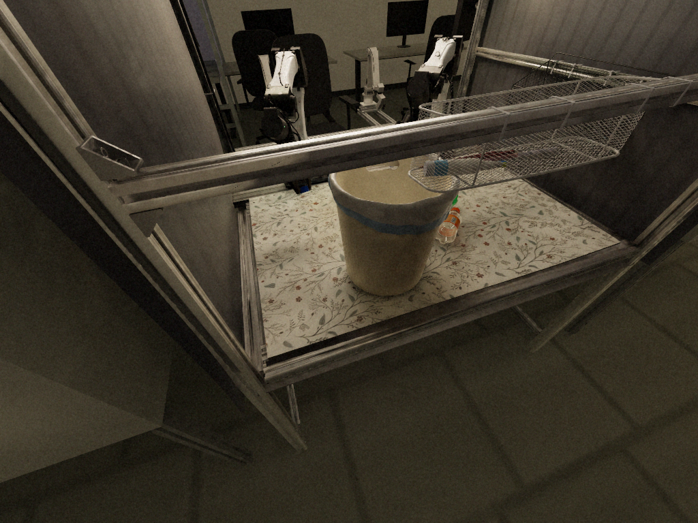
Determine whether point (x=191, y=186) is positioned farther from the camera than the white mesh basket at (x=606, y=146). Nope.
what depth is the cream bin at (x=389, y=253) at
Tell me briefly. It's about 22.4 inches away.
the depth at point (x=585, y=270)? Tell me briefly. The camera is 30.6 inches from point (x=585, y=270).
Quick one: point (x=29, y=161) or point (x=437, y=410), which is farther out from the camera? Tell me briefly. Point (x=437, y=410) is further.
